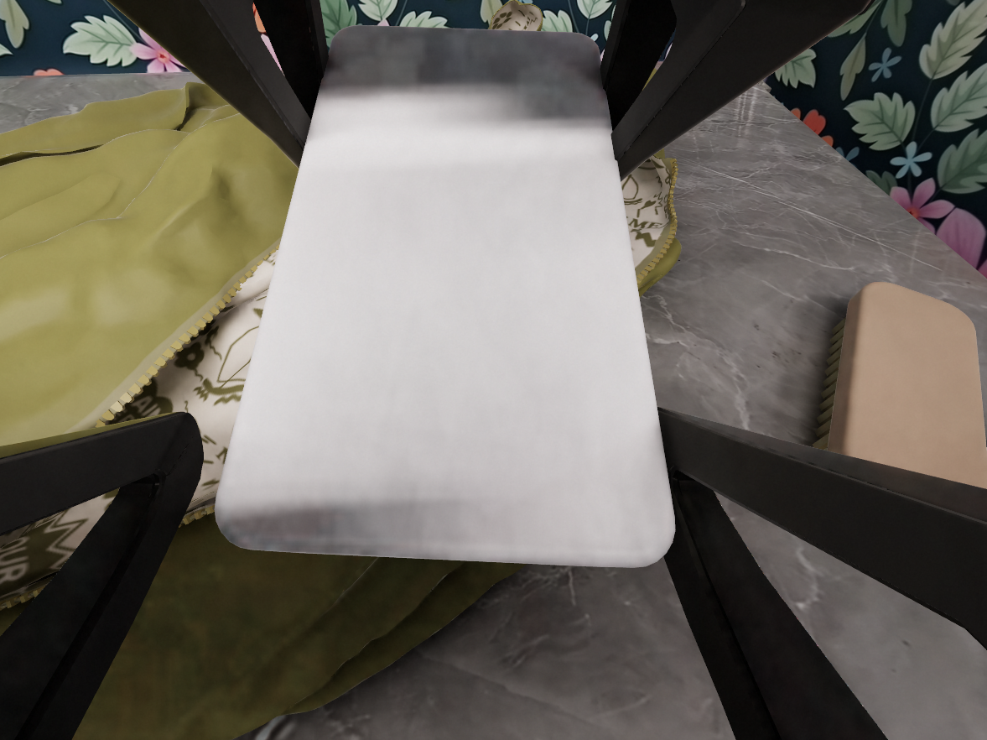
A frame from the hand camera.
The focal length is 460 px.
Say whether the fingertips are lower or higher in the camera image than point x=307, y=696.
higher

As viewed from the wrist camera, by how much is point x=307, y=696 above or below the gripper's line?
12.9 cm down

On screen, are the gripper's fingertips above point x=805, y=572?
yes

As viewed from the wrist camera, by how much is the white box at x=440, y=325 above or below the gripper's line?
2.2 cm up

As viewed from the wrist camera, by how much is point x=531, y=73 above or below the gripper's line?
7.7 cm up

